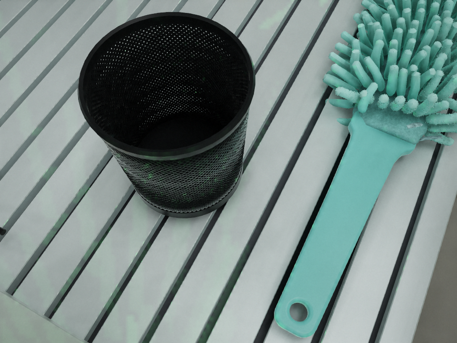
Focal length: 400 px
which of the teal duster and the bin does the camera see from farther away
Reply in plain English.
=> It's the teal duster.
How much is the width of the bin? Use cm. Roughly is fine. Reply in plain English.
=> roughly 8 cm
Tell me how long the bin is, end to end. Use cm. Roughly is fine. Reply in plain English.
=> It's about 12 cm long.
